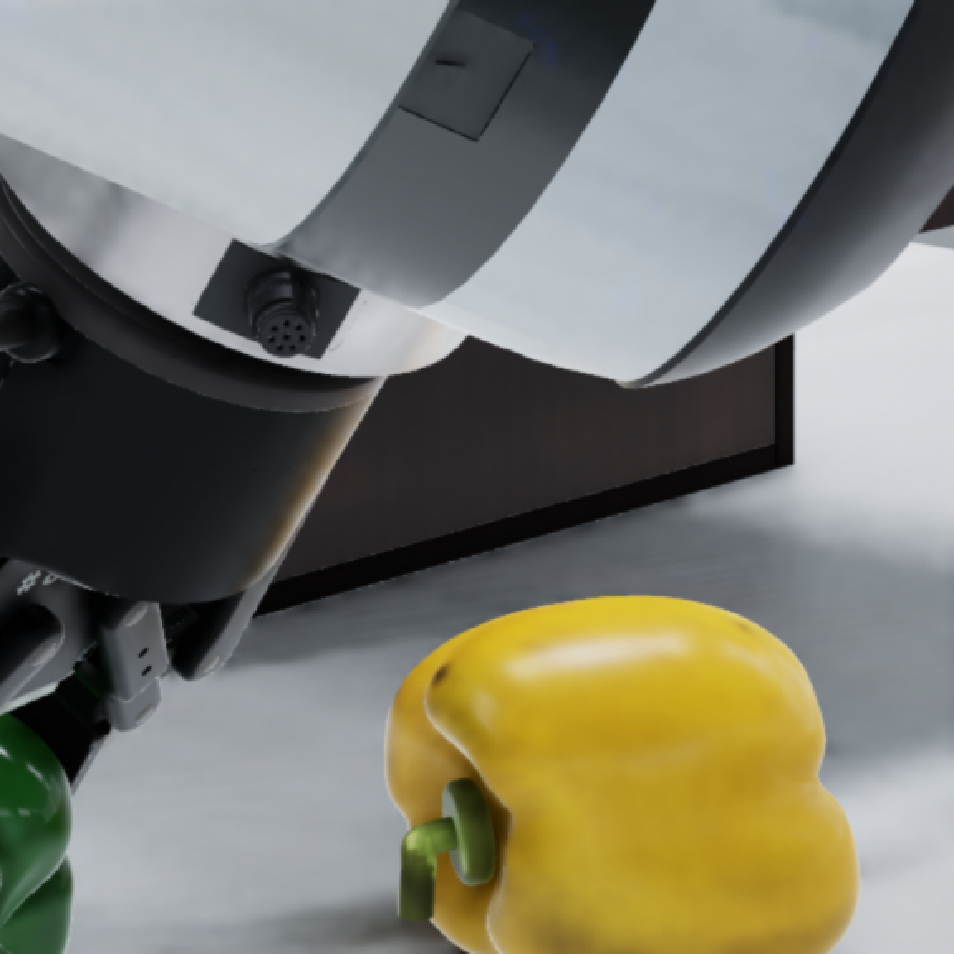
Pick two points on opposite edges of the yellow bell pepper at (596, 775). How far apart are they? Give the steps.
Actual span ≈ 8.6 cm
Endpoints: (384, 775), (817, 775)
Apparent span = 817 − 384 = 433 px
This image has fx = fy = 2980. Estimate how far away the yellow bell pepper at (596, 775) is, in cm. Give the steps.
Depth = focal length × actual span ÷ apparent span = 2980 × 8.6 ÷ 433 = 59.2 cm
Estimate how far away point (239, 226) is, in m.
0.343
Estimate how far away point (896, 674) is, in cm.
75.0
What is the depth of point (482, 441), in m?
0.869
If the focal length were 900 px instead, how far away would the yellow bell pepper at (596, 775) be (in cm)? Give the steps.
Depth = focal length × actual span ÷ apparent span = 900 × 8.6 ÷ 433 = 17.9 cm
